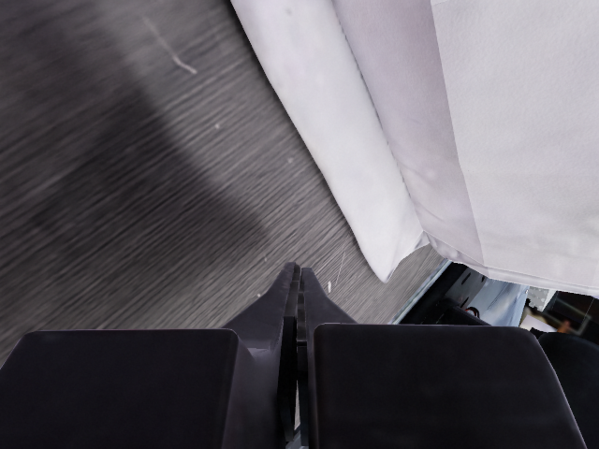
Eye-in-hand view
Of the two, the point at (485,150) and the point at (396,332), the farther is the point at (485,150).
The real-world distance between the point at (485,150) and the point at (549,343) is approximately 8.2 inches.
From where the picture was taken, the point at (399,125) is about 6.6 inches away.
